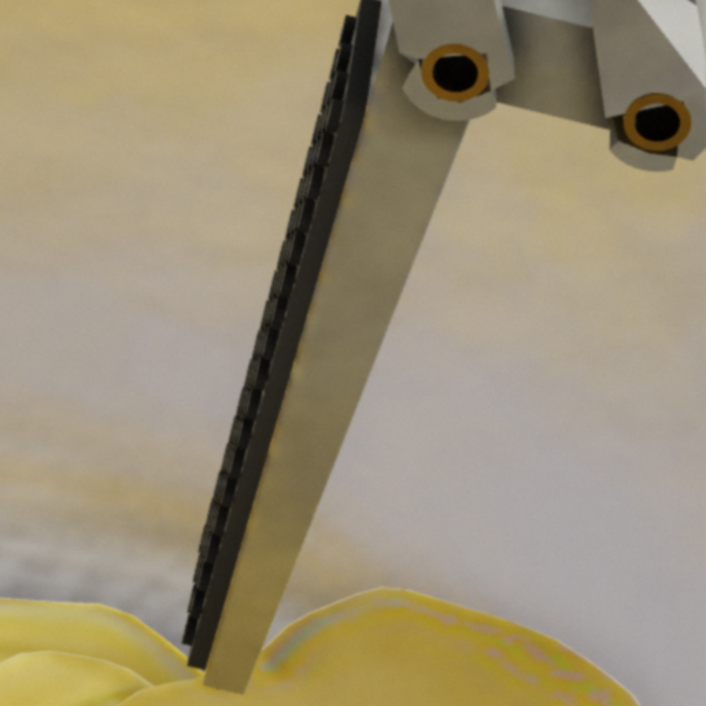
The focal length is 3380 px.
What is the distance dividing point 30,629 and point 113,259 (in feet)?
0.21

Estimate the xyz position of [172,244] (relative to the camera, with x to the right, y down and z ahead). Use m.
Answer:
(-0.024, -0.015, 0.458)

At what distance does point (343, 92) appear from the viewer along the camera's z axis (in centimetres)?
31.3

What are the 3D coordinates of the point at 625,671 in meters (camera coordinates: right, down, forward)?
(0.036, 0.042, 0.444)

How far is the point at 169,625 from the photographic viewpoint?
476 mm

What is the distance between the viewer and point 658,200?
0.41 m

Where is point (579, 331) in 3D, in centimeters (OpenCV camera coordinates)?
(2.9, -0.3, 43.0)

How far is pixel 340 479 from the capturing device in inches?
18.42

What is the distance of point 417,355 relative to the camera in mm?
450

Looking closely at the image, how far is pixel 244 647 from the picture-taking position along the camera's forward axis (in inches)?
13.65

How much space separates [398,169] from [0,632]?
13.0 centimetres

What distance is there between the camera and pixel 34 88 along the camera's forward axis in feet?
1.47

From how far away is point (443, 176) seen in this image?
1.013 ft

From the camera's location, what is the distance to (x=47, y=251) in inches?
18.20
